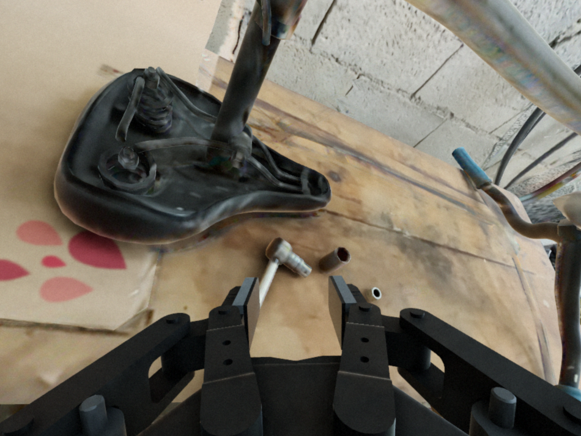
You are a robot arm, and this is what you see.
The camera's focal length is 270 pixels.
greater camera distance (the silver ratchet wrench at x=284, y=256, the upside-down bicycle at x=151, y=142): silver ratchet wrench
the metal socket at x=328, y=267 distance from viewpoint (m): 0.321
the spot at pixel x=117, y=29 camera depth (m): 0.356
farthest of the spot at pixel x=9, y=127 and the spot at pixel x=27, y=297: spot at pixel x=9, y=127
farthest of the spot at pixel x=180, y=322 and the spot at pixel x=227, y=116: spot at pixel x=227, y=116
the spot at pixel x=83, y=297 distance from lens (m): 0.211
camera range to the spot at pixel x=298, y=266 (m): 0.299
